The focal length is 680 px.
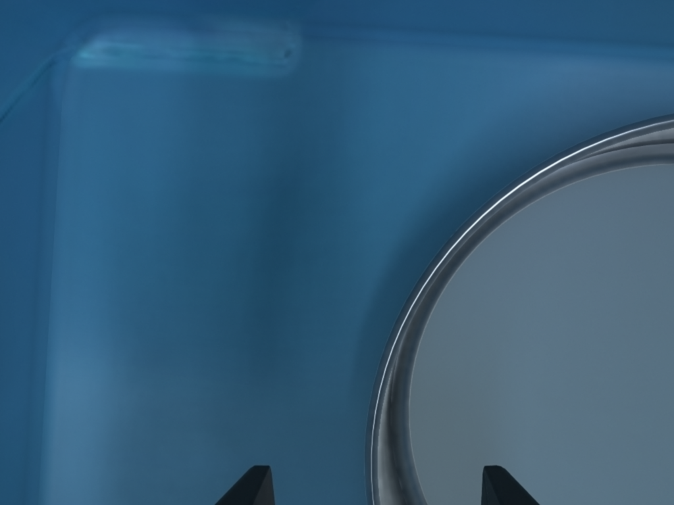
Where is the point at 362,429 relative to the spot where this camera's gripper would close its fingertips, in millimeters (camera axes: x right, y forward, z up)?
(0, 72, -8)

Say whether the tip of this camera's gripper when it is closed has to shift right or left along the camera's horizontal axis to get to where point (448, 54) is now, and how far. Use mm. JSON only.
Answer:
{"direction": "right", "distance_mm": 22}

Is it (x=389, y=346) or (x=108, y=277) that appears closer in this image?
(x=389, y=346)

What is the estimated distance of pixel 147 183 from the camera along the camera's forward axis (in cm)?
18.7

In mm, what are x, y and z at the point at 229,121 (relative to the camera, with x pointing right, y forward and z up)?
(-29, 184, 35)

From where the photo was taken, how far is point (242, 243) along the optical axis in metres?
0.185

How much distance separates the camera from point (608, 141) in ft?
0.441

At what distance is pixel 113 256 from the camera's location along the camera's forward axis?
0.190m

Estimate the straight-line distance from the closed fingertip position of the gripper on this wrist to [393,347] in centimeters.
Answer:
3.6

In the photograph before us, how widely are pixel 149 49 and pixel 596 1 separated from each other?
0.113 metres

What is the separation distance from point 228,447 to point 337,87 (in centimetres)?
10.3

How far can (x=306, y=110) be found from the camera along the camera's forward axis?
0.181m

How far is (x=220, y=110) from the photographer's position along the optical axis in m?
0.184

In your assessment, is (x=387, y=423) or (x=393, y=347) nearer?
(x=393, y=347)

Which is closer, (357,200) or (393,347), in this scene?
(393,347)

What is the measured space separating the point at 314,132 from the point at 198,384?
0.251 feet

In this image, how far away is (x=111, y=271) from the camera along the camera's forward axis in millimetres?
190

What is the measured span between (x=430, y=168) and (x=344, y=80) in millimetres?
32

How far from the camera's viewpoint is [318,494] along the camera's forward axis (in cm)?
18.7

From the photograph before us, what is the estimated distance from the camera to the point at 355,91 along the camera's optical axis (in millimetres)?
179

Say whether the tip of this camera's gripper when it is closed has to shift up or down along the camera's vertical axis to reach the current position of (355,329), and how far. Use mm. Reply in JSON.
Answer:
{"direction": "up", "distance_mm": 19}

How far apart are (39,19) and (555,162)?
0.425 ft

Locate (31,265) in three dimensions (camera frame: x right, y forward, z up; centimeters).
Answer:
(-8.3, 18.5, -0.3)

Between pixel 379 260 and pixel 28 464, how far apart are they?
115 millimetres

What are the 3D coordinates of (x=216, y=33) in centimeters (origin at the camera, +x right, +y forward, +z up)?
(-3.2, 18.2, 5.8)
